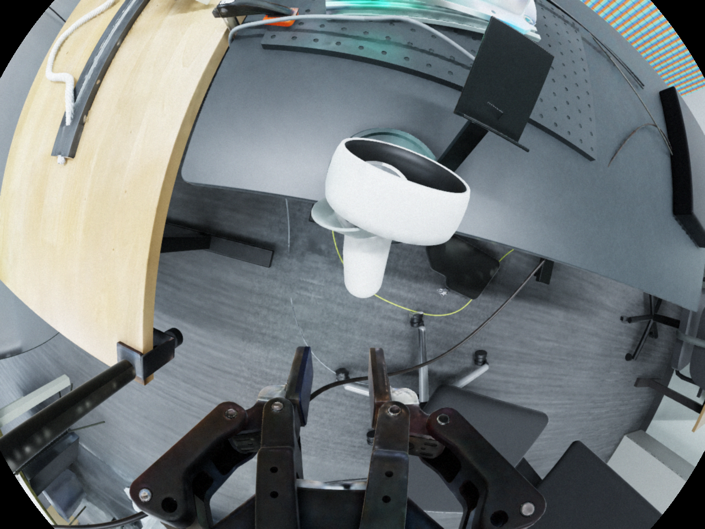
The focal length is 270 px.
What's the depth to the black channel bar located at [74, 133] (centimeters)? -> ~22.4 cm.
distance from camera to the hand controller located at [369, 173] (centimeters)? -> ~12.0 cm.
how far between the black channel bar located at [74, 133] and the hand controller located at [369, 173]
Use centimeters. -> ~46.5 cm.
